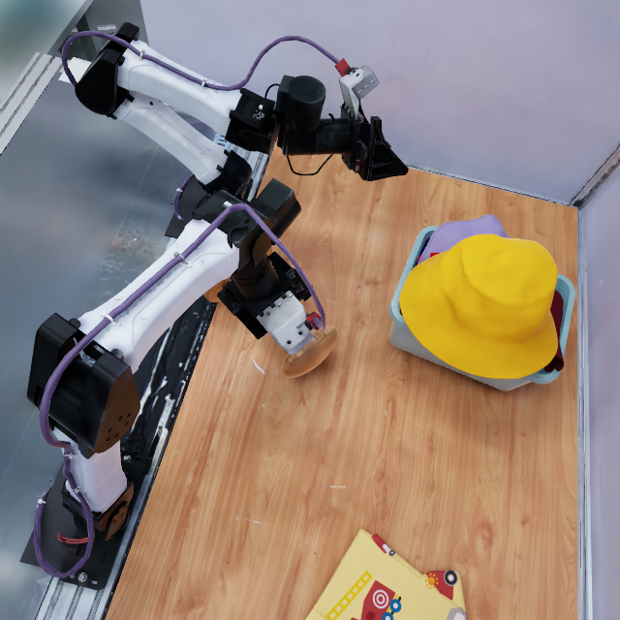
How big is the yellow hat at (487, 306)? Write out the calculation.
True span: about 21.8 cm
Edges: (400, 306), (551, 306)
Span in pixels = 551 - 400 = 151 px
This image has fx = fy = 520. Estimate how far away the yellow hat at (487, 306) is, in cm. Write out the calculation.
Depth = focal length * true span / span in pixels = 520 * 21.8 / 151 = 75.1 cm
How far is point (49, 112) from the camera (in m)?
1.170
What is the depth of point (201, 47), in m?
1.136
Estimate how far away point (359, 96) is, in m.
0.807
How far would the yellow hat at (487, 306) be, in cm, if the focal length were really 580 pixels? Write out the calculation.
Depth = focal length * true span / span in pixels = 580 * 21.8 / 151 = 83.7 cm
